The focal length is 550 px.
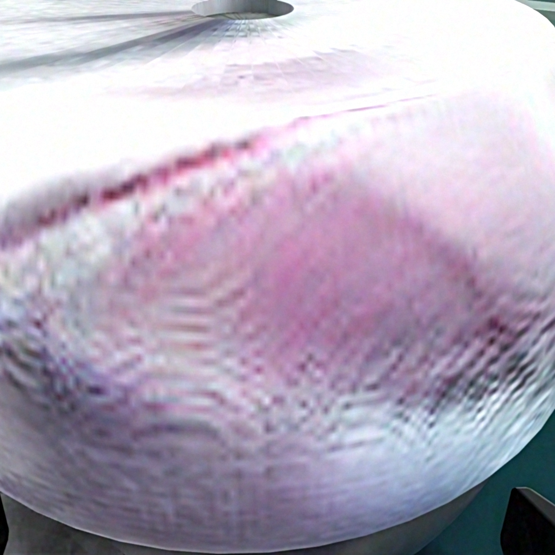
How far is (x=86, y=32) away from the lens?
2.50 inches

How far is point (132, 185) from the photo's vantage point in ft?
0.14

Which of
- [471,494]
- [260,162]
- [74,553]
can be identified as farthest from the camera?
[74,553]

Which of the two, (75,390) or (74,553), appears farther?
(74,553)

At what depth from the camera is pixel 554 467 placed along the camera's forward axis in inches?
5.58

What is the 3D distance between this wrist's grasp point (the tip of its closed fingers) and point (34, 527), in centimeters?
5.8

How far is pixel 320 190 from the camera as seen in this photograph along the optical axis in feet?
0.14

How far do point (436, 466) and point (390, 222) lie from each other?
2.6 cm

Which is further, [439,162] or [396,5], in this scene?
[396,5]

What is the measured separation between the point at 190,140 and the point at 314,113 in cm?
1.0

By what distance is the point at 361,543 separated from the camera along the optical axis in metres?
0.07

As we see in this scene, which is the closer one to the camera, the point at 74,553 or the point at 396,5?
the point at 396,5

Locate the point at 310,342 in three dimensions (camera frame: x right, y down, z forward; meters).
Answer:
(0.003, 0.005, 0.045)

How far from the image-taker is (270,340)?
0.148 ft

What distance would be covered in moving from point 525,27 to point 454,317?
0.138ft

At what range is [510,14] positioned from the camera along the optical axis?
0.07 metres

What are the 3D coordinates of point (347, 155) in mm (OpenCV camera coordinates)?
(6, -10, 44)

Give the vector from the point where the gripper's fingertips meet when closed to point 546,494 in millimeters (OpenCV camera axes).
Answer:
(70, 10, 33)

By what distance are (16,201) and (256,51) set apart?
0.03 m

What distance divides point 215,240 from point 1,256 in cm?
1.9

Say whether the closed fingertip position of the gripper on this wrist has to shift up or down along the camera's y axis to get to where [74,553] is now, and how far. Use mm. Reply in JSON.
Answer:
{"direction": "down", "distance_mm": 18}

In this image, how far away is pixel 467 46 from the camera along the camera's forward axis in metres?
0.06

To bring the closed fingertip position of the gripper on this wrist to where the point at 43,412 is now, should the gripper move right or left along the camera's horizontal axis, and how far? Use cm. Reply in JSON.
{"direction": "left", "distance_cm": 1.7}

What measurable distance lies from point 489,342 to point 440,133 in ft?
0.07

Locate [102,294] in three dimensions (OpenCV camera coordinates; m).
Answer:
(-0.014, 0.001, 0.045)

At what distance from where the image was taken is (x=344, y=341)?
0.151ft

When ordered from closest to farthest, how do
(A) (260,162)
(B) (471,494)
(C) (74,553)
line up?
(A) (260,162) → (B) (471,494) → (C) (74,553)
